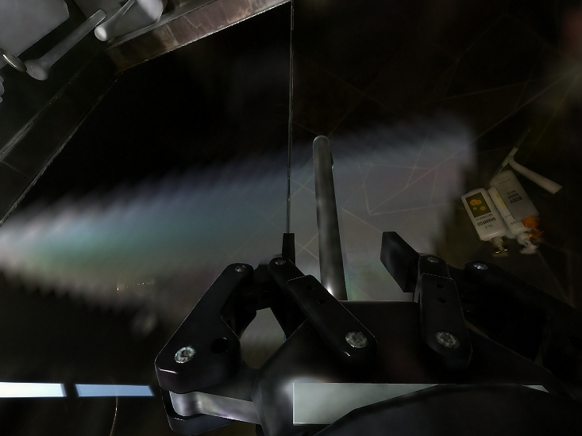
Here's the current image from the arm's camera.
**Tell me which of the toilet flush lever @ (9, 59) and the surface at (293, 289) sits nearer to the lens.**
the surface at (293, 289)

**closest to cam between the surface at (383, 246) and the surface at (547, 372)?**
the surface at (547, 372)

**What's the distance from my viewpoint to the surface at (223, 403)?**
6.9 cm

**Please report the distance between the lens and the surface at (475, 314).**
11.7 cm

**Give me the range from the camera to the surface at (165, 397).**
7.3 cm

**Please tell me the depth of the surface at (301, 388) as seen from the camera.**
6.2 cm

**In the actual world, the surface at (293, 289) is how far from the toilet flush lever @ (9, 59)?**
77.5 cm

